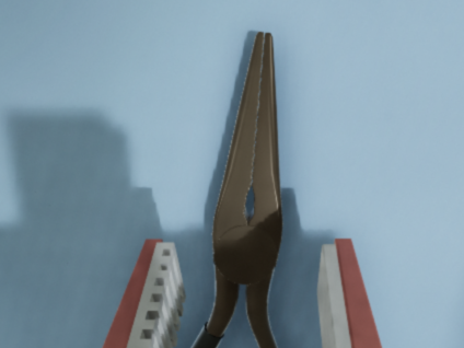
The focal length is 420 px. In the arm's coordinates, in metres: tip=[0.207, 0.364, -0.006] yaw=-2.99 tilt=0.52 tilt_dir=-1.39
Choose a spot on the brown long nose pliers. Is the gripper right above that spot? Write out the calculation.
Brown long nose pliers: pixel (243, 264)
Where the gripper would land: (253, 248)
Gap right in the picture ≈ -0.003 m
Gap up in the picture ≈ -0.005 m
Picture right, in the arm's axes = (cos(yaw), sin(yaw)) = (cos(-2.99), sin(-2.99)) = (-0.989, -0.151)
Picture up, in the arm's axes = (-sin(yaw), cos(yaw)) = (0.151, -0.989)
Move = gap right × picture right + gap up × picture up = -0.003 × (-0.989, -0.151) + (-0.005) × (0.151, -0.989) = (0.002, 0.005) m
New position = tip + move = (0.207, 0.364) + (0.002, 0.005) = (0.209, 0.369) m
Length of the move = √(0.002² + 0.005²) = 0.005 m
Lined up (within 0.02 m)? 0.005 < 0.02, so yes
